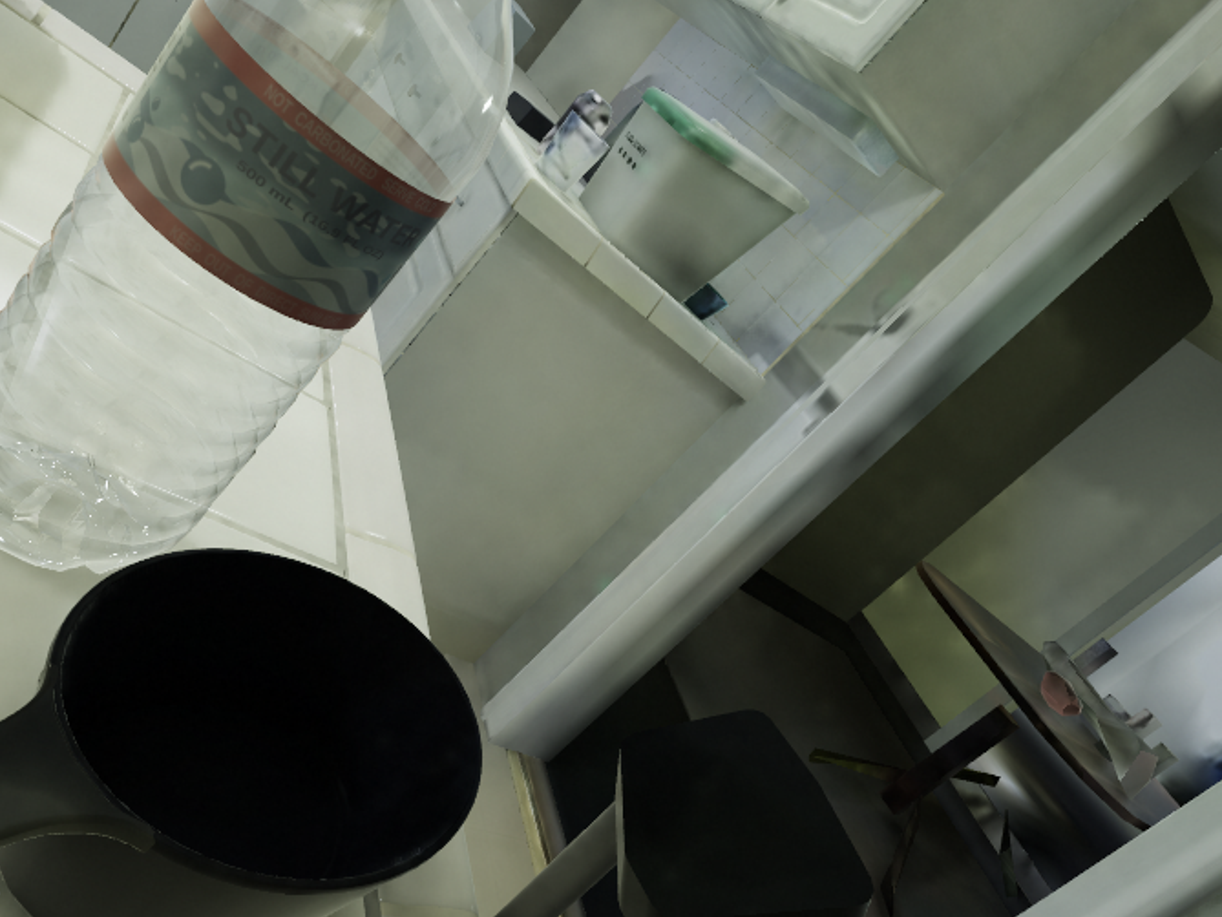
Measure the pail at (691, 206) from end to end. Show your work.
Physical span ≈ 29.2 cm
Edge pixels: (615, 142), (745, 251)
Apparent span = √((745 - 615)² + (251 - 142)²) = 170 px
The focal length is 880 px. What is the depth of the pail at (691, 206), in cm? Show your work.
Distance = focal length · physical span / apparent span = 880 · 29.2 / 170 = 151.2 cm
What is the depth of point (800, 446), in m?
1.60
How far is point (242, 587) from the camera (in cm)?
21.2
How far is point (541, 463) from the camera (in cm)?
173.4
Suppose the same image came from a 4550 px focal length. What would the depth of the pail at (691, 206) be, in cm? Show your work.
Distance = focal length · physical span / apparent span = 4550 · 29.2 / 170 = 781.5 cm
